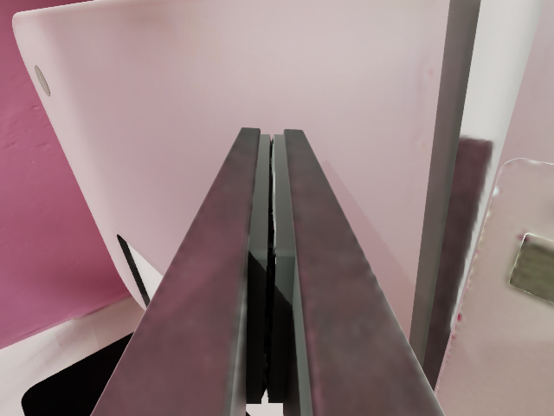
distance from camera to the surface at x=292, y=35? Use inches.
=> approx. 3.1 inches
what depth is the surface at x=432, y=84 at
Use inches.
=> approx. 2.4 inches
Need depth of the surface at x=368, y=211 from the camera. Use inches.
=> approx. 3.3 inches
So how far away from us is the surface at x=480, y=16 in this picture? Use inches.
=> approx. 3.9 inches
